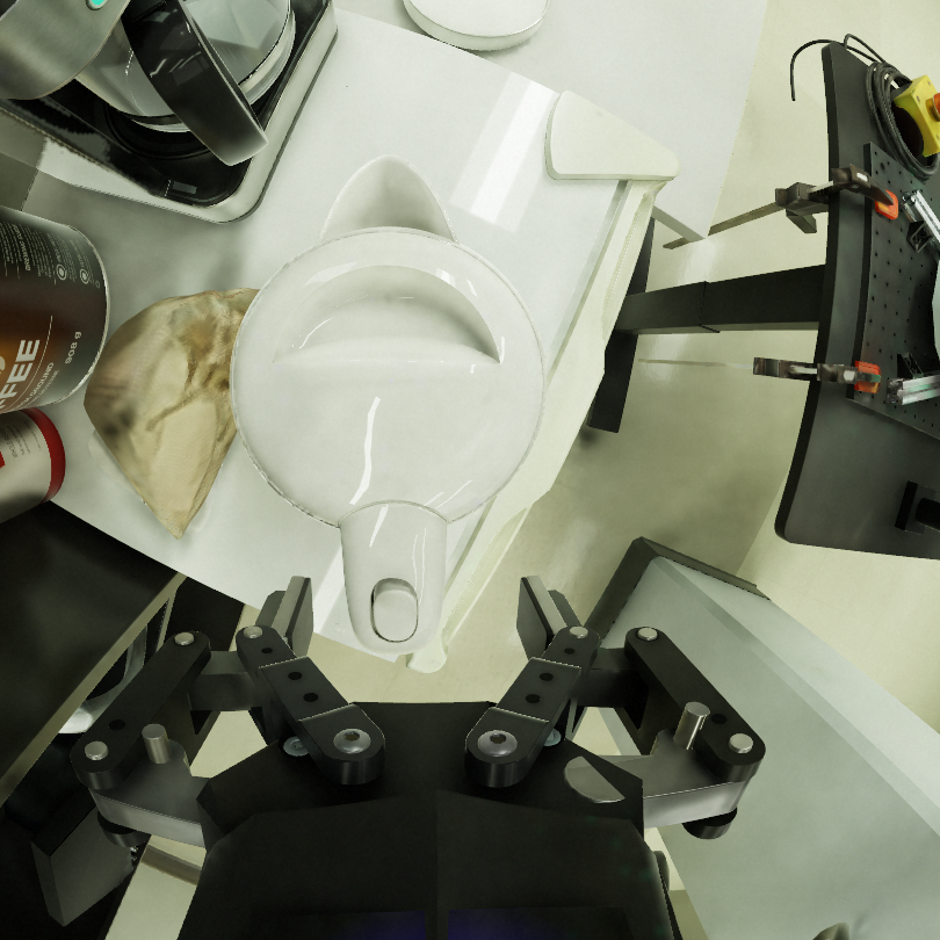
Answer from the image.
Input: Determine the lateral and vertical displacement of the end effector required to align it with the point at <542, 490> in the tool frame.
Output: Right: 10.2 centimeters / down: 1.5 centimeters.
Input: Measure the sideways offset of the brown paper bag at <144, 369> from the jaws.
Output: Left: 16.9 centimeters.
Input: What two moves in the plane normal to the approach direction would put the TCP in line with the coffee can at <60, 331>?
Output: Left: 24.2 centimeters / up: 11.0 centimeters.
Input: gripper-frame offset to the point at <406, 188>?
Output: Left: 0.3 centimeters / up: 14.9 centimeters / forward: 1.8 centimeters.
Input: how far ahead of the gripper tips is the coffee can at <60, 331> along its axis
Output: About 13.3 centimeters.
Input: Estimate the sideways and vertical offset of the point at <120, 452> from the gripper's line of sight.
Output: Left: 19.3 centimeters / up: 2.7 centimeters.
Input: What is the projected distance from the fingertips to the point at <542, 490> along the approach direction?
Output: About 20.6 centimeters.
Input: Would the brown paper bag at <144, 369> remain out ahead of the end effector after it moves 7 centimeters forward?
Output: Yep.
